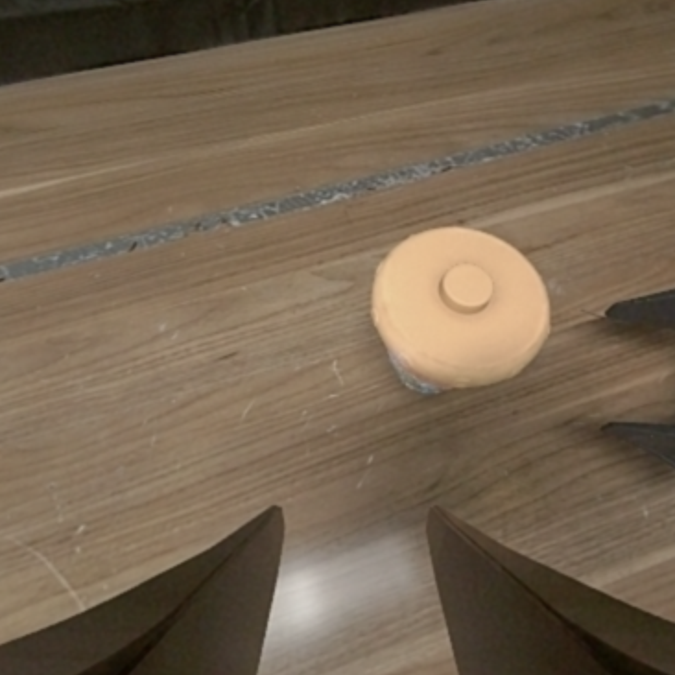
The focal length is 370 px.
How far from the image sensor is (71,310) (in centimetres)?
31.6

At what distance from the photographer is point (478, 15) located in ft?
1.593

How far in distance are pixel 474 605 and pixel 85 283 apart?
365mm

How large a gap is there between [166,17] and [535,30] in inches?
17.38

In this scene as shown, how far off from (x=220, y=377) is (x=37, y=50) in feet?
1.433

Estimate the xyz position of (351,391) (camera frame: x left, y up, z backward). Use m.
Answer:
(-0.012, -0.042, -0.281)

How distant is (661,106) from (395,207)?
0.336m

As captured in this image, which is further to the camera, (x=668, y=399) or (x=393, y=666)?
(x=668, y=399)

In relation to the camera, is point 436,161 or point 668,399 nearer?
point 668,399

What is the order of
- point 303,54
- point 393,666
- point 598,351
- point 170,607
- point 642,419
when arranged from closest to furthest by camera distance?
point 170,607, point 393,666, point 642,419, point 598,351, point 303,54

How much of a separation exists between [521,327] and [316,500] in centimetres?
17.0

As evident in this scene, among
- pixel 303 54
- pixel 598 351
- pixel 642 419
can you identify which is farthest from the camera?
pixel 303 54

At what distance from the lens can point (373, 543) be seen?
238mm

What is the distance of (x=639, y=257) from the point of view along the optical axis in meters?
0.325

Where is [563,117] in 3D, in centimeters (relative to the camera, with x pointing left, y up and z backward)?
(-24.7, 23.9, -40.3)

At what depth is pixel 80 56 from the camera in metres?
0.439

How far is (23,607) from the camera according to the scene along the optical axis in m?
0.229

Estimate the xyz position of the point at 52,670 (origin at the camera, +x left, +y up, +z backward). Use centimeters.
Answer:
(2.5, -2.9, -3.3)

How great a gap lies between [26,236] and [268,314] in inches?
9.38

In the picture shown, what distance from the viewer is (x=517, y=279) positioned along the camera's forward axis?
19.3cm

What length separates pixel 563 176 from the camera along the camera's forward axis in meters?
0.367

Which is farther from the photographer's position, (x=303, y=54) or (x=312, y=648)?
(x=303, y=54)

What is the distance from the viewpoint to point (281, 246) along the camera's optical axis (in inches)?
13.34
